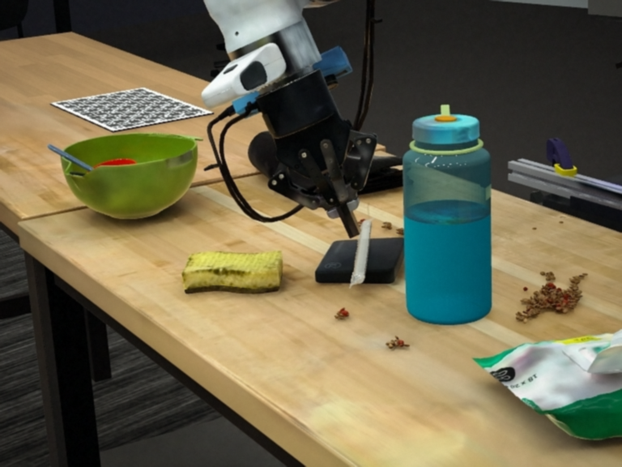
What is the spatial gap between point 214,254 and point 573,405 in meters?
0.582

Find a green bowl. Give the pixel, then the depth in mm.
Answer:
[142,188], 1739 mm

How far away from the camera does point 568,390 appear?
3.643ft

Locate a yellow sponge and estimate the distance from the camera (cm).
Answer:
[252,273], 148.8 cm

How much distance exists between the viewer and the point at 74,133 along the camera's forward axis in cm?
230.4

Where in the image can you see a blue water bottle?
(446, 276)

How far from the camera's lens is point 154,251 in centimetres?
166.4

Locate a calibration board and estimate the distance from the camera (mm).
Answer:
(129,113), 2418 mm

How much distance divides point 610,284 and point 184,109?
114.5 centimetres

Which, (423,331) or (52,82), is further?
(52,82)

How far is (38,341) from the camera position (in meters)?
1.946

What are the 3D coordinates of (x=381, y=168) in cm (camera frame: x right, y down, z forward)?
(9.8, -9.1, 183.7)

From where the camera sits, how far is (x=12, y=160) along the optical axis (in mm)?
2143

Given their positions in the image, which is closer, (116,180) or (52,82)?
(116,180)

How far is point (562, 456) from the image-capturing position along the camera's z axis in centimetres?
109.0

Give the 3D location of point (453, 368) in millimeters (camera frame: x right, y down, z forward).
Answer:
(138, 131, 1273)

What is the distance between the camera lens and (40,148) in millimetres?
2211

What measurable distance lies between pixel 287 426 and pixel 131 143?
81.1 cm

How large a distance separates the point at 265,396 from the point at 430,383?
156mm

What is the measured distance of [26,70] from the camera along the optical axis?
288.6cm

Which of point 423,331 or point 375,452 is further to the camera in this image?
point 423,331
